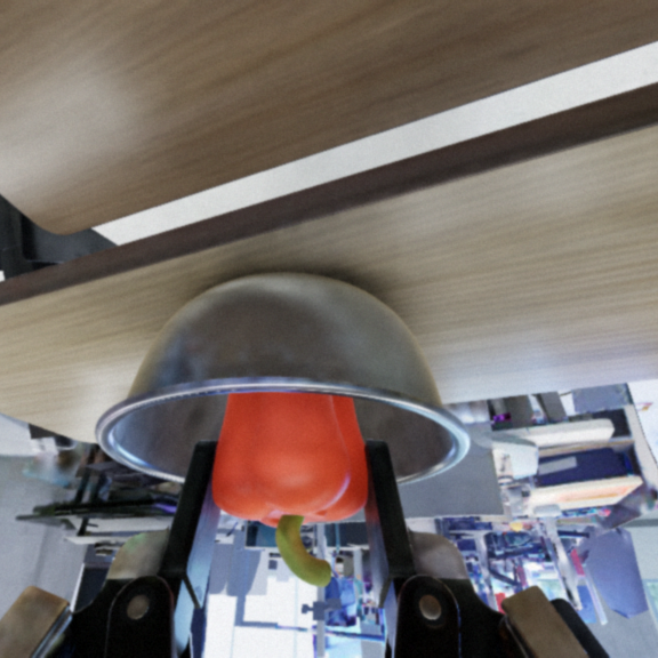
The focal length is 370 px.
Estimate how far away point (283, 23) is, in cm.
17.1
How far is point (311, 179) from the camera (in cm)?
101.5
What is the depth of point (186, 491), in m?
0.098
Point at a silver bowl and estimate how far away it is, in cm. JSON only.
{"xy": [206, 350], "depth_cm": 9.3}
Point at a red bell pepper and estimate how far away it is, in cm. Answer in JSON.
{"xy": [295, 480], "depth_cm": 9.3}
